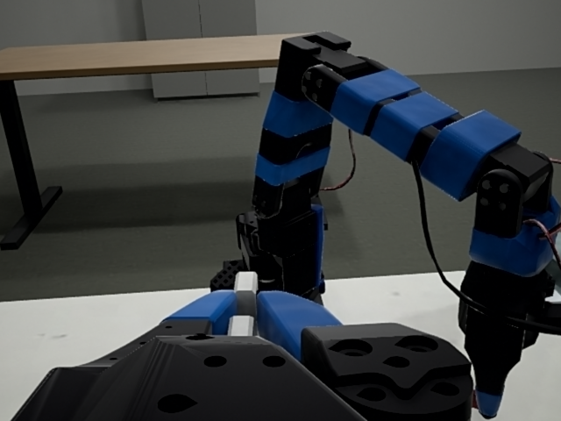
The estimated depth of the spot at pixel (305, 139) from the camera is 42.1 centimetres.
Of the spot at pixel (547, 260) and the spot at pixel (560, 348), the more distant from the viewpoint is the spot at pixel (560, 348).
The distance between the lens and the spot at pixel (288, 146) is 41.0 centimetres.
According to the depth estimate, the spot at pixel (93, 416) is 7.3 centimetres from the camera.
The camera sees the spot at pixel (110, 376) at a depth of 8.4 centimetres.
